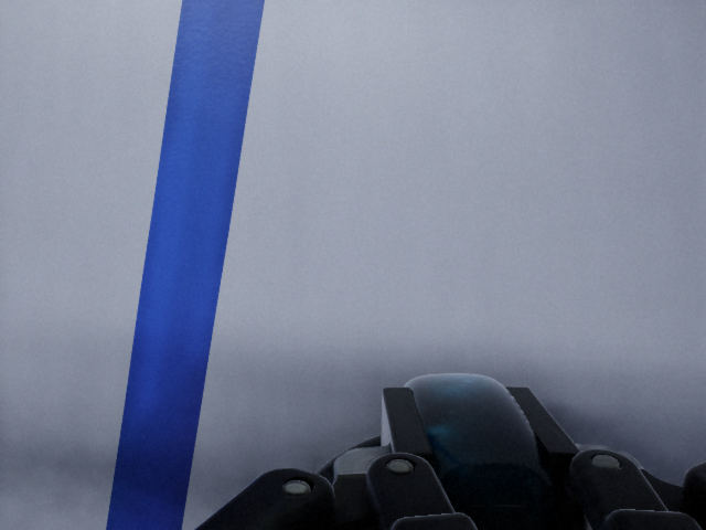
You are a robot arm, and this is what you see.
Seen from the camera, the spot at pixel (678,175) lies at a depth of 21.4 centimeters.
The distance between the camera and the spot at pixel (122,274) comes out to 21.0 centimeters.
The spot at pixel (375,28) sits 20.5 centimeters from the camera.
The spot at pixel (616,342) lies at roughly 22.0 centimeters from the camera.
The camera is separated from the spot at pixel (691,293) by 21.9 centimeters.
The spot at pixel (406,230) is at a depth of 21.2 centimeters.
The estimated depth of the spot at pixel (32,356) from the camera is 21.2 centimeters.
